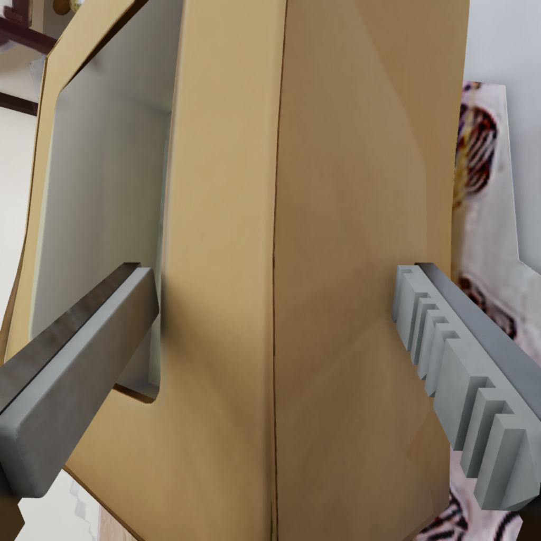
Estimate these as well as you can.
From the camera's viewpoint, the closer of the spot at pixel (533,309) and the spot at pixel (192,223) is the spot at pixel (192,223).
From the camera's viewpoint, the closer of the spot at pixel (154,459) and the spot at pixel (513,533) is the spot at pixel (154,459).
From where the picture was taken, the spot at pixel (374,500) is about 78 millimeters away.
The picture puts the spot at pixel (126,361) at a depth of 67 millimeters.
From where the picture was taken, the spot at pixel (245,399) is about 62 millimeters away.
